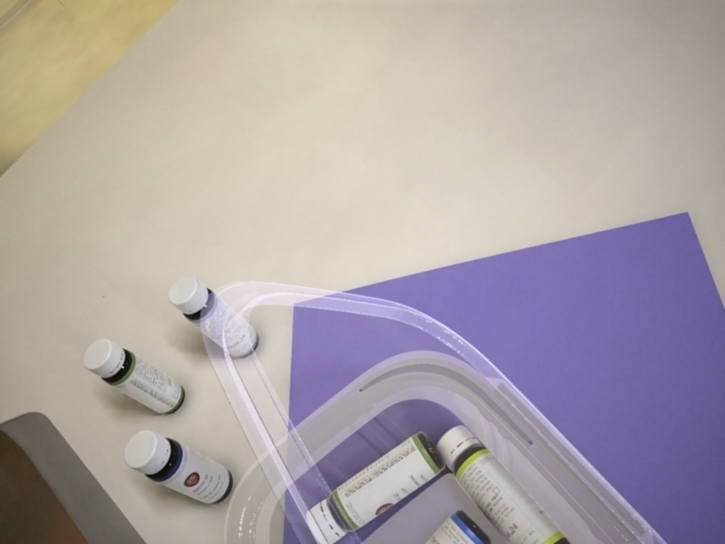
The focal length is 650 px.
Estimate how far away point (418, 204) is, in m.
0.47
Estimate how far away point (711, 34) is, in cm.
45.0
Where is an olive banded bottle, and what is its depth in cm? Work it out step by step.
Pixel: (134, 377)
Edges: (135, 399), (156, 368)
Span in the image = √((156 − 135)² + (399 − 368)²) = 37 px
True span ≈ 2.3 cm
Distance = focal length × true span ÷ span in the image = 650 × 2.3 ÷ 37 = 40.4 cm
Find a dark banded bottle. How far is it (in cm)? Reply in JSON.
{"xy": [187, 462], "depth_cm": 36.3}
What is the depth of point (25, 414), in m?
0.51
